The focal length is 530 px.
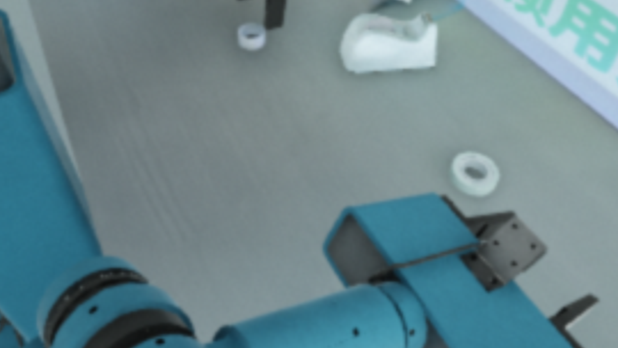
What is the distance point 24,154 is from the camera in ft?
1.731

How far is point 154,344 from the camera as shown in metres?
0.221

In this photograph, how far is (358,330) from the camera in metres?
0.267

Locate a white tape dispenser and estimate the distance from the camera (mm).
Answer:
(355,49), 634 mm

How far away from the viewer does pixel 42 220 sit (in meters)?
0.610

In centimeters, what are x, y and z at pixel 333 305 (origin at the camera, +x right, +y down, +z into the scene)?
(1.2, 6.4, 27.4)

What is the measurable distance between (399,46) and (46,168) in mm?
421

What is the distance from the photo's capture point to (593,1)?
23.85 inches

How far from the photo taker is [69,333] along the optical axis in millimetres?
237

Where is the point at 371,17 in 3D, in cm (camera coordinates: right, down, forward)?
(7.8, -19.7, 64.3)

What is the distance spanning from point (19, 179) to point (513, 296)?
480 mm

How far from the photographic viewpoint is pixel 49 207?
23.59 inches

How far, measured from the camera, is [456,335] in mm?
291
